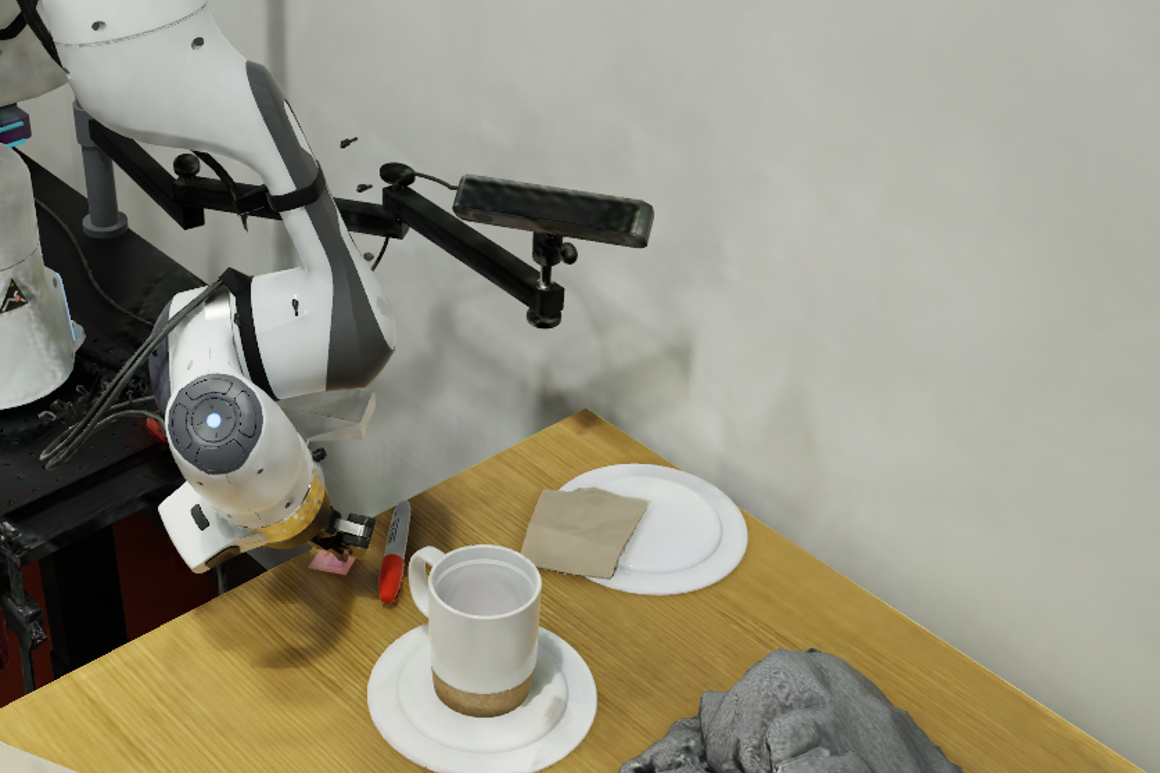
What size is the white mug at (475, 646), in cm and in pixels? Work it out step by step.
True size ≈ 13.9 cm
Endpoints: (475, 544), (475, 717)
Size in the image = 717 − 544 = 173 px
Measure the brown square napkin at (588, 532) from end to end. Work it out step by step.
True size ≈ 9.2 cm
Endpoints: (530, 520), (628, 541)
Size in the image = √((628 − 530)² + (541 − 520)²) = 100 px
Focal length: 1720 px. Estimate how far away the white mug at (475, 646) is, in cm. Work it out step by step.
Depth = focal length × true size ÷ size in the image = 1720 × 13.9 ÷ 173 = 138.2 cm
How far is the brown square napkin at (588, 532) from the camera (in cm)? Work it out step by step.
Depth = focal length × true size ÷ size in the image = 1720 × 9.2 ÷ 100 = 158.2 cm
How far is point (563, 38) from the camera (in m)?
1.64
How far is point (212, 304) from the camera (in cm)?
128.9
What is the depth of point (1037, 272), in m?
1.33
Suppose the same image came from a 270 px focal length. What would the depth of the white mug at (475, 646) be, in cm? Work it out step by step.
Depth = focal length × true size ÷ size in the image = 270 × 13.9 ÷ 173 = 21.7 cm
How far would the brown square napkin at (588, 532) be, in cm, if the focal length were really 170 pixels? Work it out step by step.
Depth = focal length × true size ÷ size in the image = 170 × 9.2 ÷ 100 = 15.6 cm
